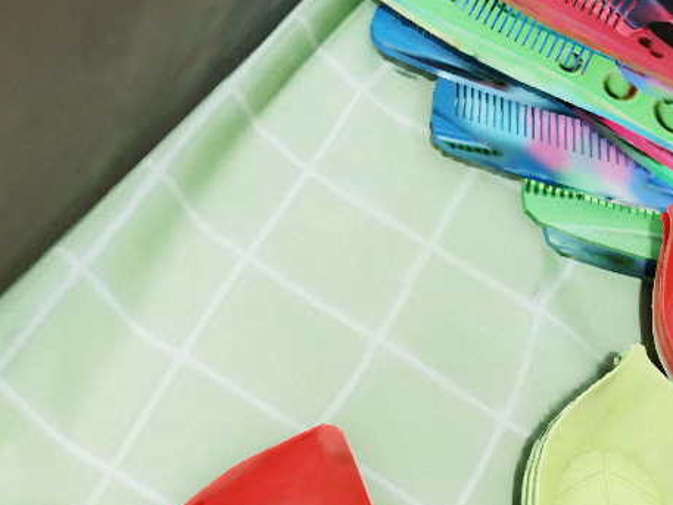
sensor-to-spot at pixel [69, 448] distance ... 319 millimeters
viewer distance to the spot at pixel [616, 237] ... 394 millimeters
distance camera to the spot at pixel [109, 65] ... 286 millimeters
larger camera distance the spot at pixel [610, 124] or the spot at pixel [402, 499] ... the spot at pixel [610, 124]
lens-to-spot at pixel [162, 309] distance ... 342 millimeters
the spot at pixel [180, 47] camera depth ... 329 millimeters
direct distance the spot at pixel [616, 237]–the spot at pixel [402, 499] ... 128 millimeters
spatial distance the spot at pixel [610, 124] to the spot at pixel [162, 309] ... 180 millimeters
